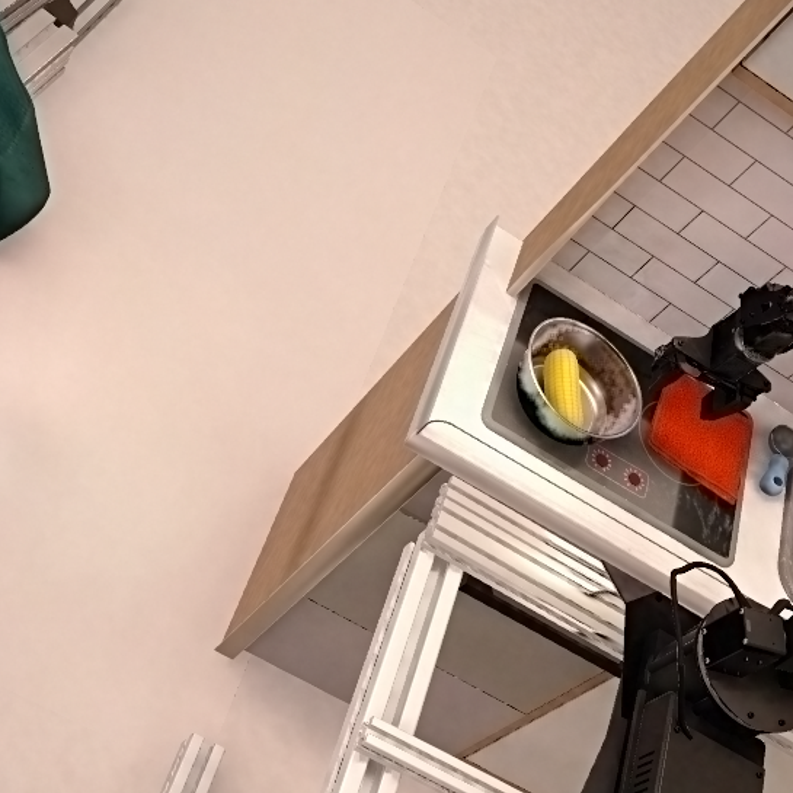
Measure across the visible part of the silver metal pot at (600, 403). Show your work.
Actual size ≈ 11.8 cm
Edge pixels: (522, 358), (640, 417)
Size in the image = √((640 - 522)² + (417 - 358)²) = 132 px
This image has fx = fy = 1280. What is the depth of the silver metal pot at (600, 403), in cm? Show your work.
Distance from the camera = focal length × actual size / size in the image = 1280 × 11.8 / 132 = 114.4 cm
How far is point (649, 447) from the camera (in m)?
1.193
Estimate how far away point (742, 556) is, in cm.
119.0
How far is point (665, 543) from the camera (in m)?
1.149
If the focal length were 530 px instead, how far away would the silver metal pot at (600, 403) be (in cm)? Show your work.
Distance from the camera = focal length × actual size / size in the image = 530 × 11.8 / 132 = 47.4 cm
